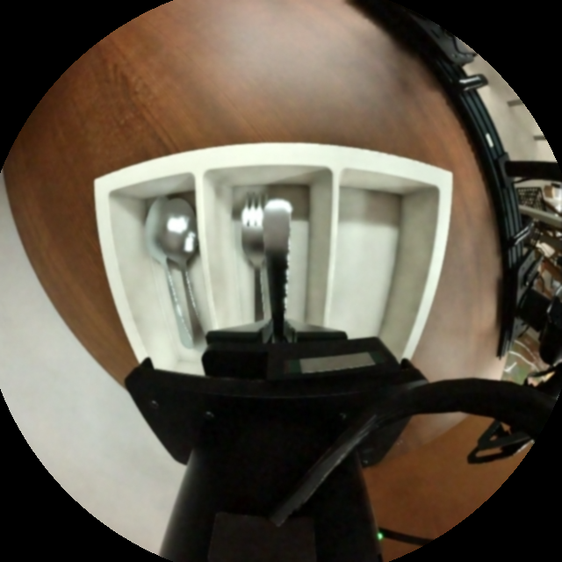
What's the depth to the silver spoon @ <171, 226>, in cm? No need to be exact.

17

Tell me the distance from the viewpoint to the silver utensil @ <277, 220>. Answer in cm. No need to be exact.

12

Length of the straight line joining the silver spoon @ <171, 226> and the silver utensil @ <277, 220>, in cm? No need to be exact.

11

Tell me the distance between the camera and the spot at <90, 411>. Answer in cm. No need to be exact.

21

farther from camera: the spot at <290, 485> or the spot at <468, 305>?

spot at <468, 305>

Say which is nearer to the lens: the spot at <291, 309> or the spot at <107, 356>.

spot at <291, 309>

